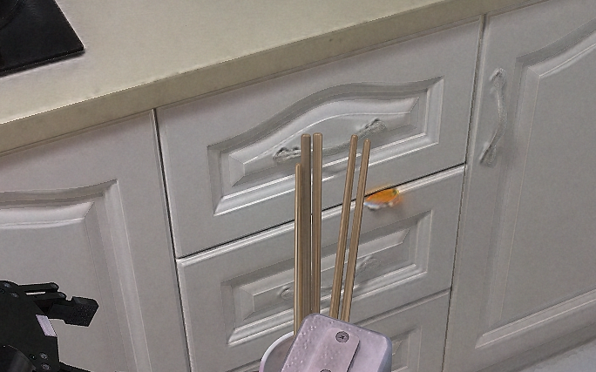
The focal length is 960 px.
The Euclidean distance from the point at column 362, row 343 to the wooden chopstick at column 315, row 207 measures 25 cm.
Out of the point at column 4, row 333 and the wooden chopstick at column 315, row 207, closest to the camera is the point at column 4, row 333.
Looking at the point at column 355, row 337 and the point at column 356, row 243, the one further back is the point at column 356, row 243.
